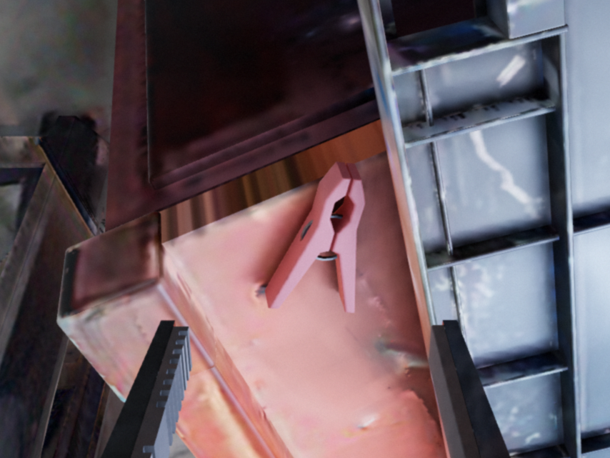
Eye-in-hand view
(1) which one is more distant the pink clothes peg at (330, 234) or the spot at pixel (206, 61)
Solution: spot at pixel (206, 61)
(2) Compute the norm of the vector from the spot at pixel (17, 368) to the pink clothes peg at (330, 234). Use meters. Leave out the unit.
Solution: 0.483
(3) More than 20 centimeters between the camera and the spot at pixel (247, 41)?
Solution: Yes.
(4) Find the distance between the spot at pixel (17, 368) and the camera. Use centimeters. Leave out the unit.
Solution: 63.4
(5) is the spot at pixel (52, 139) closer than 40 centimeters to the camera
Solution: No.
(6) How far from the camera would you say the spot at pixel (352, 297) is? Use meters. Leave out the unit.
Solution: 0.252
